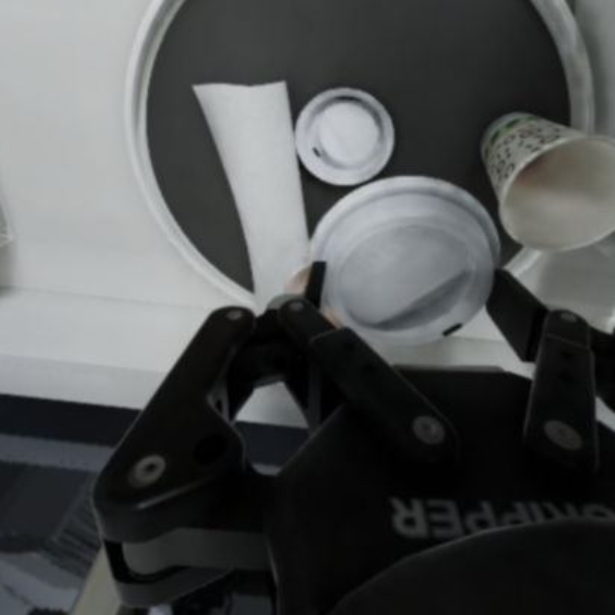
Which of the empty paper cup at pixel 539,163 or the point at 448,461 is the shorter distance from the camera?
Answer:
The point at 448,461
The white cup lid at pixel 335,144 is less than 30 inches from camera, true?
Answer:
Yes
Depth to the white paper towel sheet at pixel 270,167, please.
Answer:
Approximately 11.4 inches
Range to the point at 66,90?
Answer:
Approximately 13.0 inches
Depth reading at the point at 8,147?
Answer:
Approximately 15.5 inches
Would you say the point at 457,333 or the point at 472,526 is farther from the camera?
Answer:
The point at 457,333
